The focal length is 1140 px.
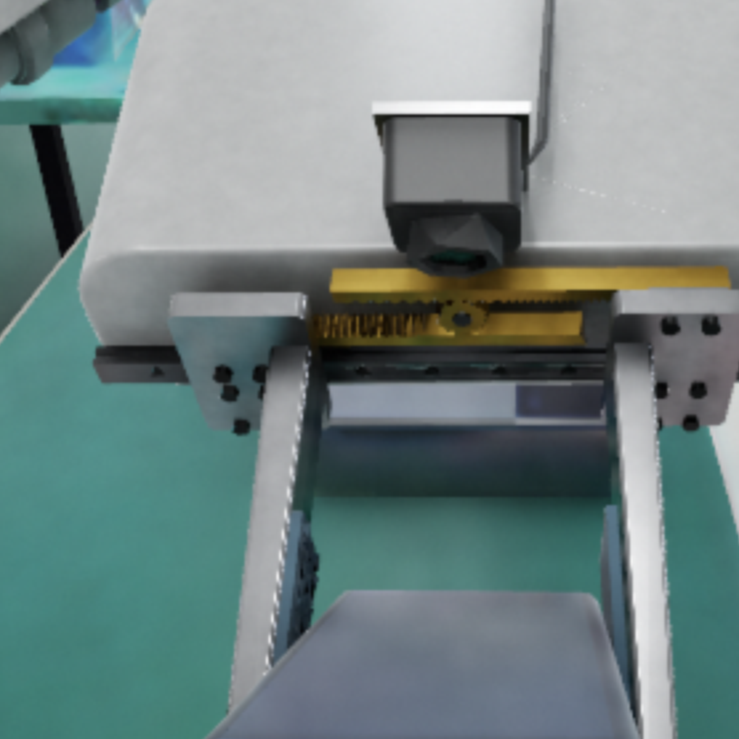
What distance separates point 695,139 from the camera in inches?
9.41

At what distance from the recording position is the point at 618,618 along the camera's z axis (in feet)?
0.61

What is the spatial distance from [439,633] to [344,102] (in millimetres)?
124

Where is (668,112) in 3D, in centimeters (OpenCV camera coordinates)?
(6.5, -5.5, 24.5)

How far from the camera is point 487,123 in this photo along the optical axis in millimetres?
199

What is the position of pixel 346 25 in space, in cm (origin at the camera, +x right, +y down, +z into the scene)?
(-0.4, -7.9, 27.2)

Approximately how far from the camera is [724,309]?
8.46 inches

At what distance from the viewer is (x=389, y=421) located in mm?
537

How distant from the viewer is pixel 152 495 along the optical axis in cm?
57.3

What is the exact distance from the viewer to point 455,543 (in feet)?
1.71

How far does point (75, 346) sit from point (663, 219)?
1.776 ft

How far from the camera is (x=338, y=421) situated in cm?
54.0

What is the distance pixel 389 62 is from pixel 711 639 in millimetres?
294

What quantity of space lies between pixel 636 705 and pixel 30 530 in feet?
1.40

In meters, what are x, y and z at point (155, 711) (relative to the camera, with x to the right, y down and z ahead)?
(-0.081, 0.132, 0.446)

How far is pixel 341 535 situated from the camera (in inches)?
20.99
